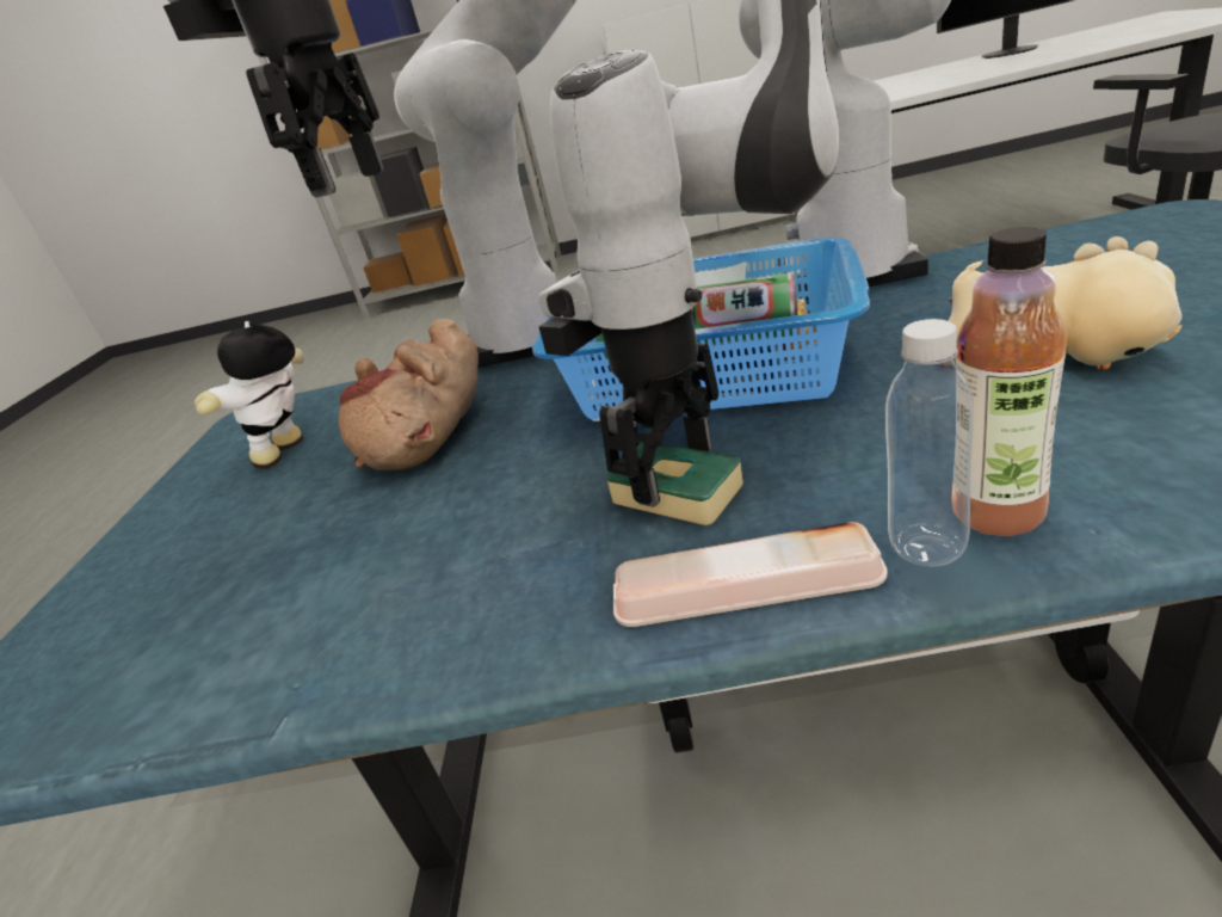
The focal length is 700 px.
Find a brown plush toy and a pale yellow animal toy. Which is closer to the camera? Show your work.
Brown plush toy: at (426, 394), depth ≈ 77.6 cm
Pale yellow animal toy: at (1102, 314), depth ≈ 63.2 cm
Compare the depths: 63.2 < 77.6
Closer: pale yellow animal toy
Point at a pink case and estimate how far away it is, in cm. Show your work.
Location: (668, 576)
Endpoints: (613, 595), (880, 551)
Apparent span = √((880 - 613)² + (595 - 551)²) = 271 px
Actual span ≈ 19.2 cm
Depth = focal length × actual span / apparent span = 700 × 19.2 / 271 = 49.6 cm
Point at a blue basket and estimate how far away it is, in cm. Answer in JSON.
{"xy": [843, 290], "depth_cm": 75.2}
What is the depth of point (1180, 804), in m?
1.01
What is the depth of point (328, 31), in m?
0.59
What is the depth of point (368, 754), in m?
0.50
